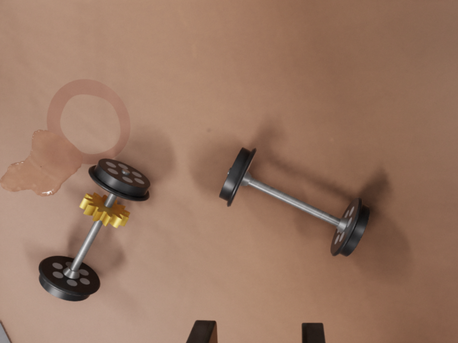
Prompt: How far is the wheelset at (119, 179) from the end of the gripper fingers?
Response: The gap is 26.6cm.

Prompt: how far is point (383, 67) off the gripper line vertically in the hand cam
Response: About 11.6cm up.

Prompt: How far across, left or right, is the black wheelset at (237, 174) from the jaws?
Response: Looks like 3.2cm to the left.

